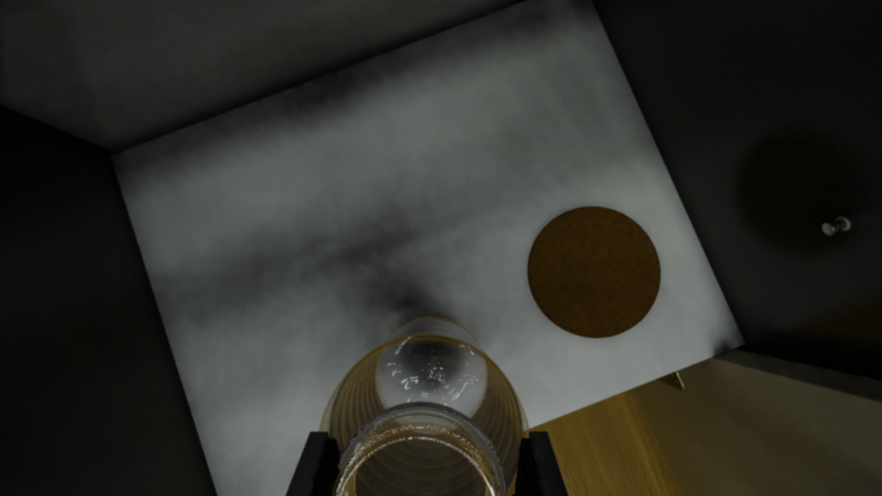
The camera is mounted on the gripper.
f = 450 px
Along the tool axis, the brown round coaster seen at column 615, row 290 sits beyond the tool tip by 18.8 centimeters.
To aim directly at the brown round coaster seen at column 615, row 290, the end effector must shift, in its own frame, down.
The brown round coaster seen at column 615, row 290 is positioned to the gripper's right.
